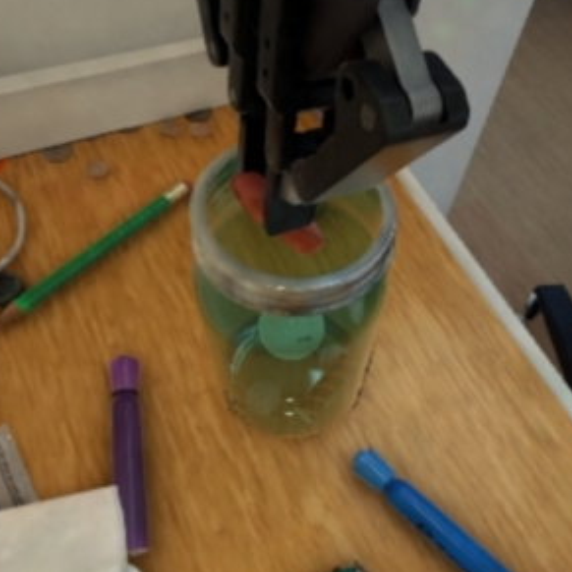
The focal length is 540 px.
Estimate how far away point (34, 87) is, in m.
0.403
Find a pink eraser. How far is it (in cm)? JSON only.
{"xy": [244, 185], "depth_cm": 21.6}
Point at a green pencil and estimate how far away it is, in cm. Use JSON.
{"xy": [73, 266], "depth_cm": 38.3}
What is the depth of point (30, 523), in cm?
29.0
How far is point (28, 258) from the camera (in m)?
0.395
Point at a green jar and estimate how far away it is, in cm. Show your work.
Location: (266, 394)
Edge pixels: (206, 345), (373, 355)
Span in pixels = sqrt((373 - 206)^2 + (355 - 345)^2) = 167 px
Physical span ≈ 8.7 cm
Distance from the camera = focal length * physical span / span in pixels = 540 * 8.7 / 167 = 28.1 cm
